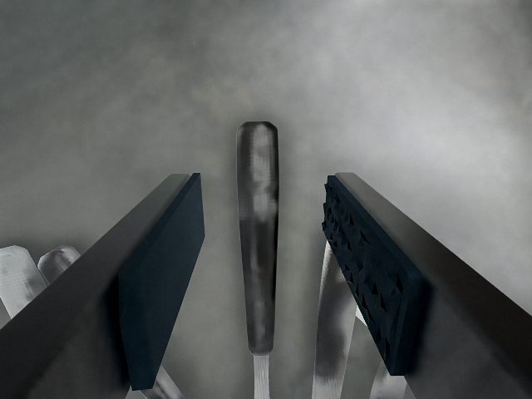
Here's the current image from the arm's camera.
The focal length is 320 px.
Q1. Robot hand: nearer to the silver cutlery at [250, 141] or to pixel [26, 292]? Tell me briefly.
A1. Looks like the silver cutlery at [250, 141].

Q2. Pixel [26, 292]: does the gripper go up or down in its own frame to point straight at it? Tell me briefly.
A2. It's down.

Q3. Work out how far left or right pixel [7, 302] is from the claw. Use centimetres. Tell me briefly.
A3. 10.3 cm left, approximately.

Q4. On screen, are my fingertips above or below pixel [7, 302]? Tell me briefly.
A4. In the camera image, the fingertips are above pixel [7, 302].

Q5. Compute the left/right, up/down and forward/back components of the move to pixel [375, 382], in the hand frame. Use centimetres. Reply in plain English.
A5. To get to pixel [375, 382]: 5.3 cm right, 9.7 cm down and 2.2 cm forward.

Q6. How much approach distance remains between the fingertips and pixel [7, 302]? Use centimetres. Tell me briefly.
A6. Pixel [7, 302]: 2.2 cm.

